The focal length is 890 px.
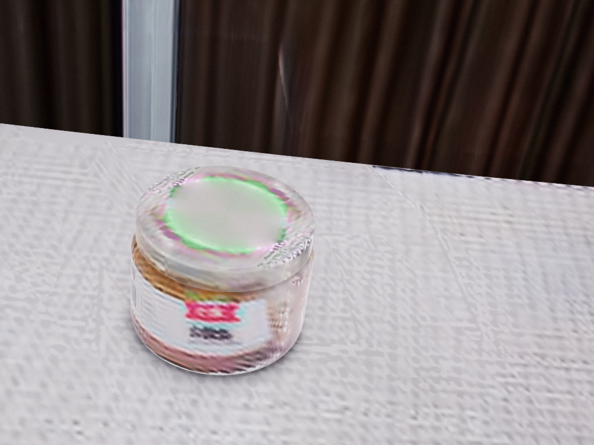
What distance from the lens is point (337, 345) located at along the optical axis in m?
0.44

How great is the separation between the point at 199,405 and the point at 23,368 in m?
0.08

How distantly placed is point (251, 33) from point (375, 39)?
0.09 metres

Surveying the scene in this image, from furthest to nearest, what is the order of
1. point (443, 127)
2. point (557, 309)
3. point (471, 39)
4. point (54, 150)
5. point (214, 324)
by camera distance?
point (443, 127) → point (471, 39) → point (54, 150) → point (557, 309) → point (214, 324)

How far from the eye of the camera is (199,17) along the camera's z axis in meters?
0.67

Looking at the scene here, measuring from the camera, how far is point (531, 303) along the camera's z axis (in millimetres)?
487

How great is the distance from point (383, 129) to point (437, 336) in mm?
260

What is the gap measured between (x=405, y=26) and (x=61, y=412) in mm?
376

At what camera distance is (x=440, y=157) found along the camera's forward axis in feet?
2.23

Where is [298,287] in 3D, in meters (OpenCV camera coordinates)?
(0.001, 0.030, 0.405)

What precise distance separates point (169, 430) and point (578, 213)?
0.31 metres

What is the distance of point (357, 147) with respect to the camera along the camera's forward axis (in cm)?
69.4

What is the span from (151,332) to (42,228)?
4.63 inches

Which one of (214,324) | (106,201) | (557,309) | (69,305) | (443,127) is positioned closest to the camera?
(214,324)

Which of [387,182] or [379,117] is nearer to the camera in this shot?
[387,182]

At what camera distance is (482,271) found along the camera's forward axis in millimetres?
505

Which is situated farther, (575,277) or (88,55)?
(88,55)

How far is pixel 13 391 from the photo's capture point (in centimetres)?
39.3

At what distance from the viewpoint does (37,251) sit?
1.551ft

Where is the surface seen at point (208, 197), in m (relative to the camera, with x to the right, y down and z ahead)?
(-0.042, -0.012, 0.418)

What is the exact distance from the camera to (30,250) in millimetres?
473

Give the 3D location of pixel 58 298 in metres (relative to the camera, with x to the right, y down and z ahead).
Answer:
(-0.120, 0.038, 0.446)

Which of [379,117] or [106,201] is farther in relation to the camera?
[379,117]
